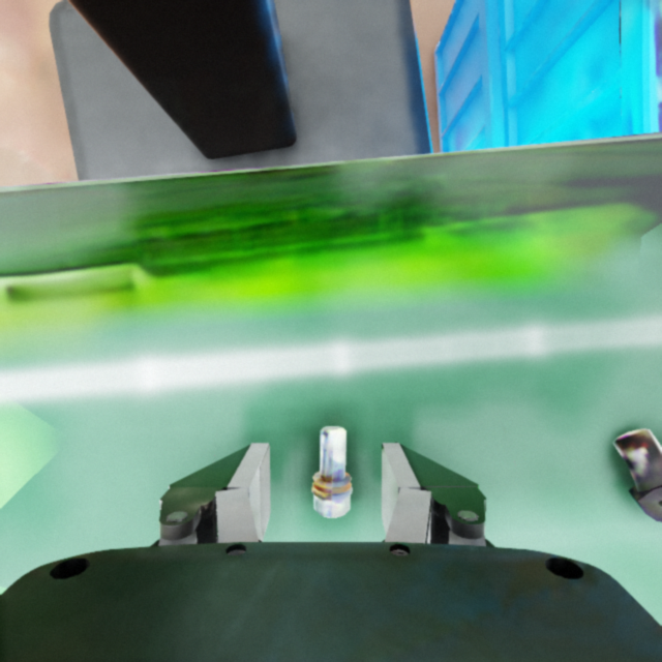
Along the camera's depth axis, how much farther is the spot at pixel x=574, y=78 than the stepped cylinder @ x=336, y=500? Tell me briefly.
Approximately 11.2 inches.
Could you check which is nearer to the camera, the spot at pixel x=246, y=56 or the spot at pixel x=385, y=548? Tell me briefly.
Looks like the spot at pixel x=385, y=548.
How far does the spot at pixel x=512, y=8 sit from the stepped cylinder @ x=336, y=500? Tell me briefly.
Roughly 26.9 inches in a straight line.
